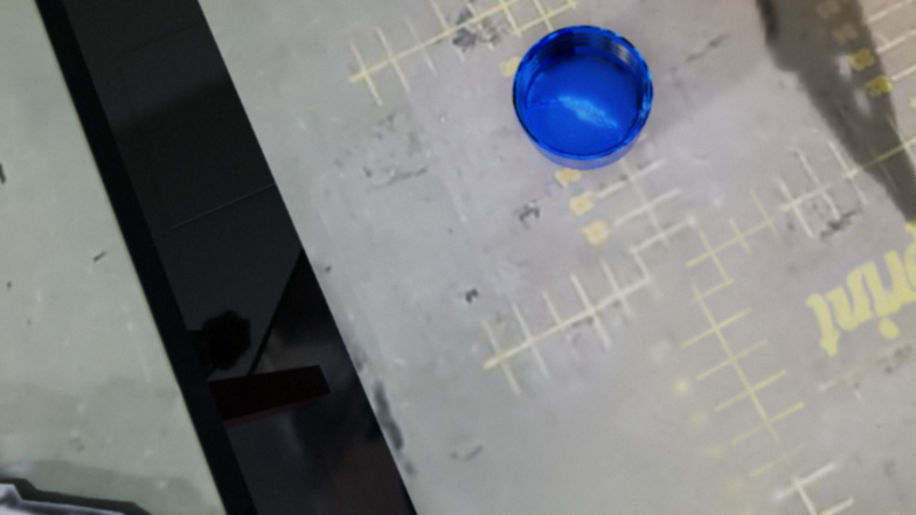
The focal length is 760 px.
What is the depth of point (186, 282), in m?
0.964
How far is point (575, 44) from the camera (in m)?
0.235
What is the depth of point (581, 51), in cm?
24.2
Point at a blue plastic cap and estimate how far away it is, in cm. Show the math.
Location: (606, 81)
Endpoints: (552, 31), (616, 160)
Apparent span = √((616 − 552)² + (160 − 31)²) = 144 px
Real span ≈ 4.3 cm
Distance = focal length × real span ÷ apparent span = 760 × 4.3 ÷ 144 = 22.7 cm
